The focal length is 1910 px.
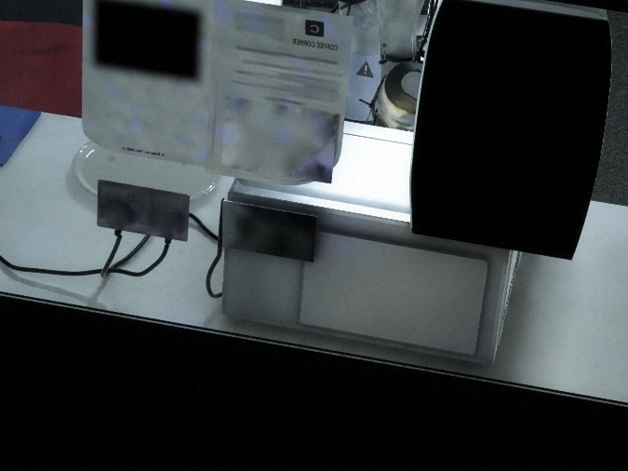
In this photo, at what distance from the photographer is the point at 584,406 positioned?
2957mm

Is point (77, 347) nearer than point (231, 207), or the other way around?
point (231, 207)

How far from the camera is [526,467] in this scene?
3.049 m

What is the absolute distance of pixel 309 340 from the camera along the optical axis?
3025 mm

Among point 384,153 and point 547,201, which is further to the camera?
point 384,153

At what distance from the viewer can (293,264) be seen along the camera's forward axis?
2954 mm

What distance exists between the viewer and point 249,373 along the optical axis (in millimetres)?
3057

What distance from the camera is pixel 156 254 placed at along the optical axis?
319.4 cm

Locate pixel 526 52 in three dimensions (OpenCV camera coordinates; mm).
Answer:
(295, -254, 2655)

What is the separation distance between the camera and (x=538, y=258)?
10.712 feet

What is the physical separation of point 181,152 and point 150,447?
1.914 ft

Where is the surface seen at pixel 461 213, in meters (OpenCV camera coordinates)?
(0.218, -0.032, 2.815)

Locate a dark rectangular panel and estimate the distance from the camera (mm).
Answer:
(245, 227), 2907 mm

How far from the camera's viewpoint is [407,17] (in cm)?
330.3

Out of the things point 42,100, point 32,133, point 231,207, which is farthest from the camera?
point 42,100

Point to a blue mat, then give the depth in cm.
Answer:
(7, 116), 352.4 cm

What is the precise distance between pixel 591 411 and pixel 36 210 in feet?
3.313

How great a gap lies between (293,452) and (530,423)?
0.399 metres

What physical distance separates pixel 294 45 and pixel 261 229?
0.323 m
